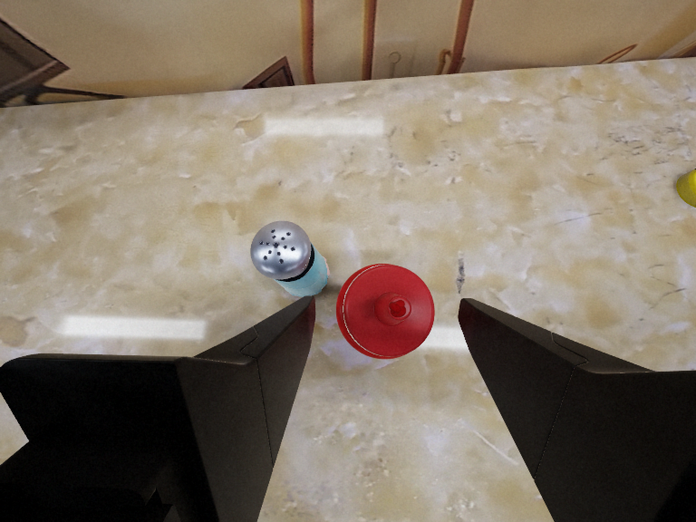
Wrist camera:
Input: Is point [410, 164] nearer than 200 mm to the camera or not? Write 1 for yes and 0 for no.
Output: 0
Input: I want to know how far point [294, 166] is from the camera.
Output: Approximately 273 mm.
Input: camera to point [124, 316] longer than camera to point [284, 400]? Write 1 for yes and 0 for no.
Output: 1
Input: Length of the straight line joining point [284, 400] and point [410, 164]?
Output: Approximately 252 mm.
